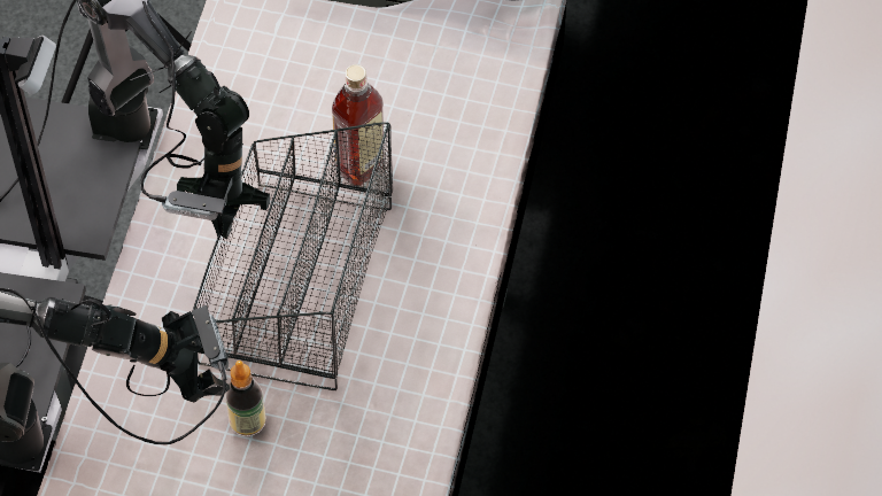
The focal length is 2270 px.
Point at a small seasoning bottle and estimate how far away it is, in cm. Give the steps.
Position in the image: (246, 423)
Edge pixels: (227, 410), (264, 404)
Apparent span = √((264 - 227)² + (410 - 404)²) = 37 px
Real span ≈ 5.6 cm
Distance = focal length · real span / apparent span = 2270 · 5.6 / 37 = 343.6 cm
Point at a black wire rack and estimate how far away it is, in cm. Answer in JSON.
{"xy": [279, 327], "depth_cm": 338.9}
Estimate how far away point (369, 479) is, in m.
3.43
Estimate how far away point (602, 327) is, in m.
4.45
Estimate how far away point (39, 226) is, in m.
3.53
